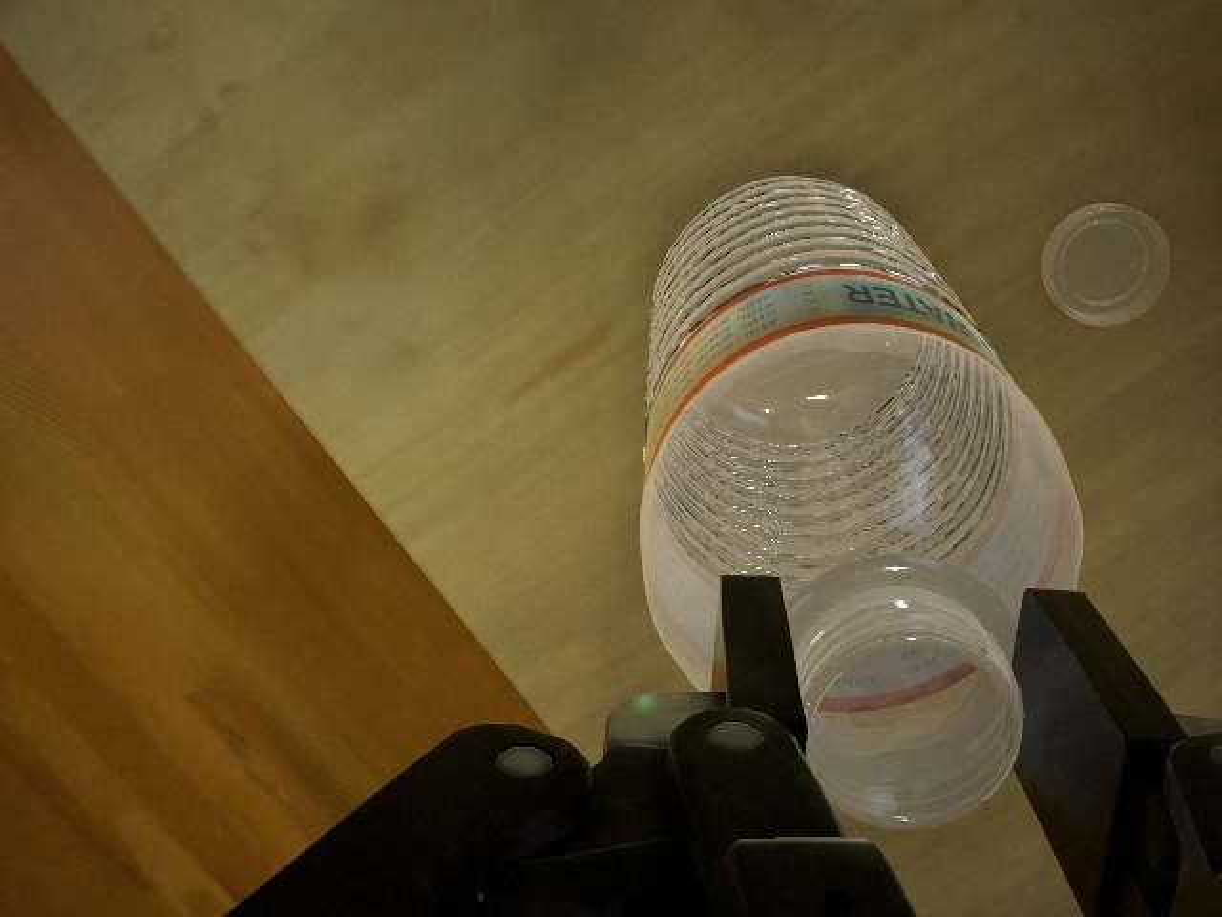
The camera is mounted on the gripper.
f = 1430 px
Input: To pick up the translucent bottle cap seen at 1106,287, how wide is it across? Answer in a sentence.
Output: The real-world width of the translucent bottle cap seen at 1106,287 is close to 1.2 inches.
